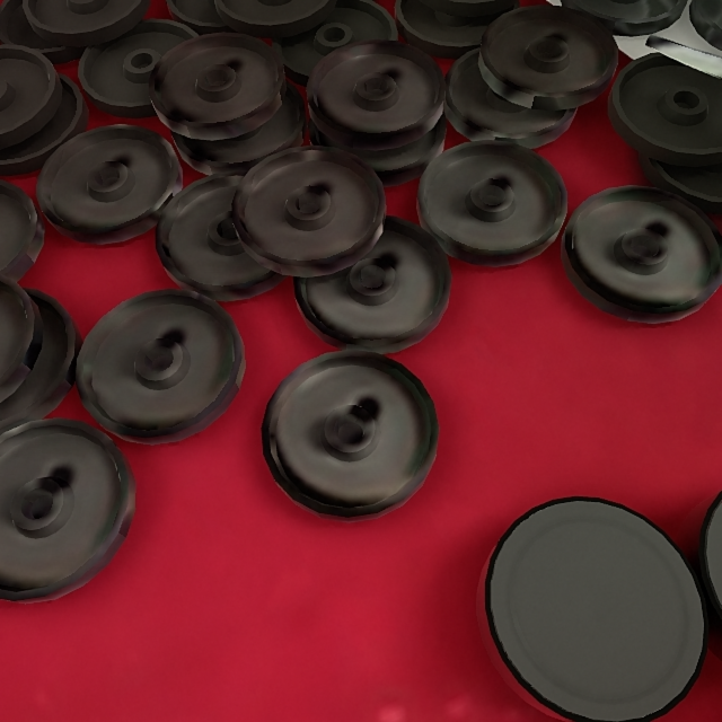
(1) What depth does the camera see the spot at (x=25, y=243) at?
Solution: 0.152 m.
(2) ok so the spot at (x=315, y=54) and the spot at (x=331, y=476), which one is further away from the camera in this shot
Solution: The spot at (x=315, y=54).
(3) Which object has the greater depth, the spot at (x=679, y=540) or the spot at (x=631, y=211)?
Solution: The spot at (x=631, y=211).
